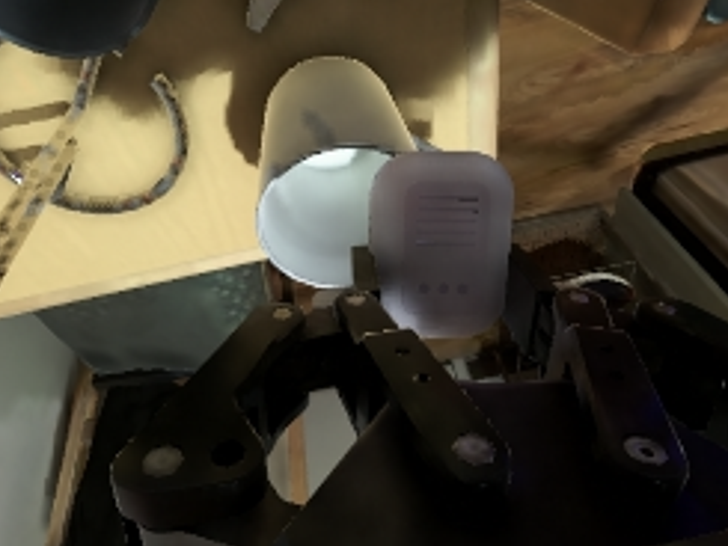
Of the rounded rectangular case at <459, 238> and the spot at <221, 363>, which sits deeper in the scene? The rounded rectangular case at <459, 238>.
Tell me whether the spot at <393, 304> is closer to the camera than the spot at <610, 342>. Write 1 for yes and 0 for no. 0
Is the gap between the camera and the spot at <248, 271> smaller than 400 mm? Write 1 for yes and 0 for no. 0
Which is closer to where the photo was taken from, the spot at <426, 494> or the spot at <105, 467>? The spot at <426, 494>.
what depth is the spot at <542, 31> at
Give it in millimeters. Approx. 1093 mm.
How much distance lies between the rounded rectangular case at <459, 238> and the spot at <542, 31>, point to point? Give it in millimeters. Approx. 1129 mm.
